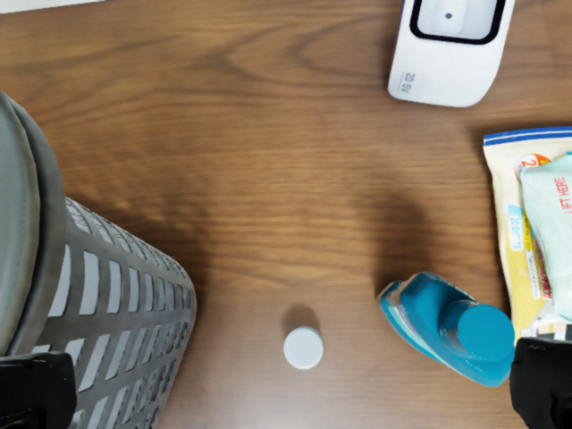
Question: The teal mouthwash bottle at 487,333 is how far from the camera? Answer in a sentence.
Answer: By my estimate, the teal mouthwash bottle at 487,333 is 7 inches from the camera.

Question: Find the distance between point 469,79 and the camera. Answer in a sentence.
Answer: From the viewpoint of this photo, point 469,79 is 13 inches away.

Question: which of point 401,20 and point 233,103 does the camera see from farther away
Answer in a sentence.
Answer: Comparing point 233,103 and point 401,20, the more distant object is point 233,103.

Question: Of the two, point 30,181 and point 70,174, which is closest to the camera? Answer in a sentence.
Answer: Checking point 30,181 against point 70,174, the one with less depth is point 30,181.

